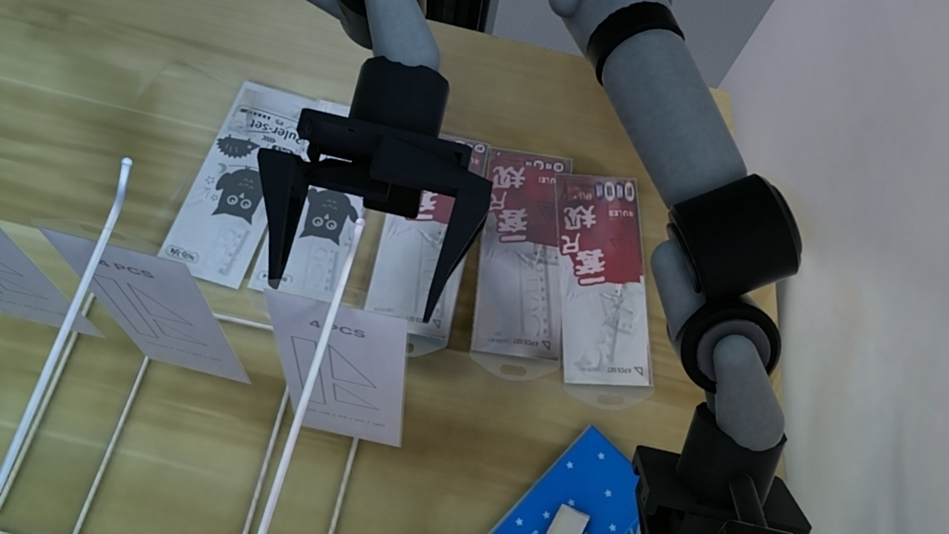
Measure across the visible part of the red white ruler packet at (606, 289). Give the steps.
Physical size ≈ 8.4 cm
Edge pixels: (559, 292), (646, 288)
Size in pixels = √((646 − 559)² + (292 − 288)²) = 87 px
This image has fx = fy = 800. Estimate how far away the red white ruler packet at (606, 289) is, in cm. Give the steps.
Distance from the camera = focal length × physical size / size in pixels = 800 × 8.4 / 87 = 77.2 cm
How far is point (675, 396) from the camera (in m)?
0.709
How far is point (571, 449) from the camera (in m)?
0.668
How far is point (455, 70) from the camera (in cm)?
82.9
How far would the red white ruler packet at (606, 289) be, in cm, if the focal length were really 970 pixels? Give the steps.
Distance from the camera = focal length × physical size / size in pixels = 970 × 8.4 / 87 = 93.7 cm
